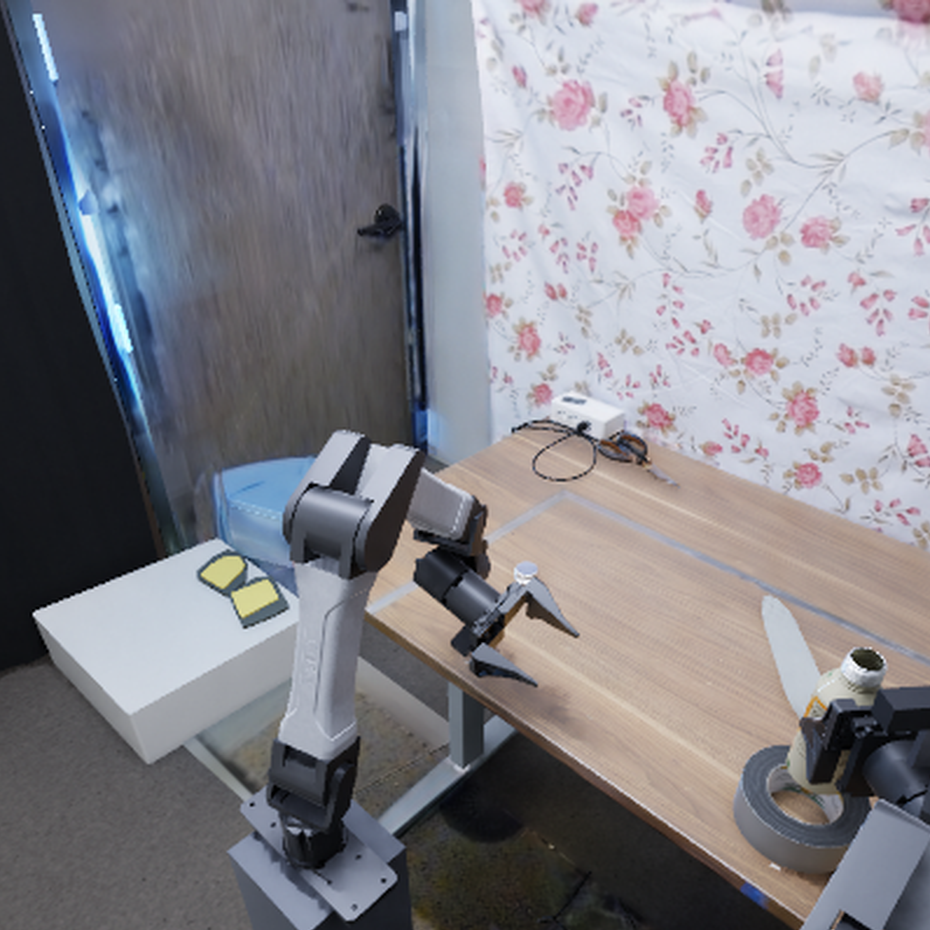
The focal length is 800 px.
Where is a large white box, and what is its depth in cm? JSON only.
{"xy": [230, 653], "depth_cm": 210.6}
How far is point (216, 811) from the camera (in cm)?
194.0
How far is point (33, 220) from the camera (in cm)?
185.9
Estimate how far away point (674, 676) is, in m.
1.093
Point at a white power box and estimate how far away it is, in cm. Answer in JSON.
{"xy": [601, 426], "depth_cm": 159.1}
